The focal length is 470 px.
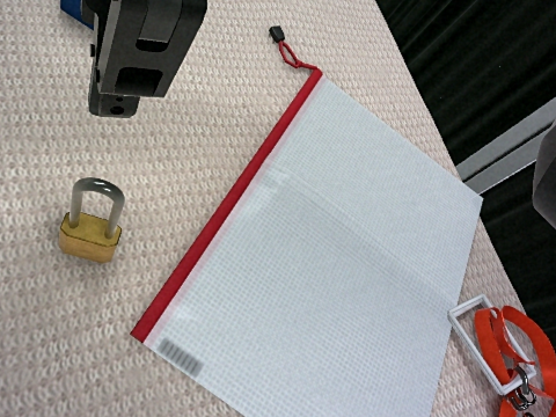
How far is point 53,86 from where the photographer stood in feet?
1.159

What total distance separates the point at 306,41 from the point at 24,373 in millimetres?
405

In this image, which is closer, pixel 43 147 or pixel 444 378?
pixel 43 147

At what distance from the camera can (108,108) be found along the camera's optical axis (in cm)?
20.6

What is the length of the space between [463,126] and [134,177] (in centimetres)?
50.4

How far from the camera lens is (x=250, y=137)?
0.413m

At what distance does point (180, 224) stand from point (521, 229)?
1.583 feet

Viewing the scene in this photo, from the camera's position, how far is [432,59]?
72.2 cm

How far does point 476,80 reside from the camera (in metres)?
0.655

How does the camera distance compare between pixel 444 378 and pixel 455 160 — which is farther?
pixel 455 160

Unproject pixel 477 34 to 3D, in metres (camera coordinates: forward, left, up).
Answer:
(0.650, -0.270, 0.237)

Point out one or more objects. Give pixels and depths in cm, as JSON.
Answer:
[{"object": "orange lanyard", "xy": [500, 381], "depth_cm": 39.0}, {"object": "gold padlock", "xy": [78, 239], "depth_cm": 28.0}, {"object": "translucent white pouch", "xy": [311, 272], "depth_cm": 37.4}]

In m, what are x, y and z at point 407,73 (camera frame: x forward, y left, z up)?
(0.553, -0.149, 0.157)

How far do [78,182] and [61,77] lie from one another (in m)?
0.164

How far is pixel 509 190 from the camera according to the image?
0.630 meters

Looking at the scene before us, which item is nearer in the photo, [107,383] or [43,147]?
[107,383]

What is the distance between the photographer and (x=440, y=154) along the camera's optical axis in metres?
0.513

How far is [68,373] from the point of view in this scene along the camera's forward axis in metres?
0.274
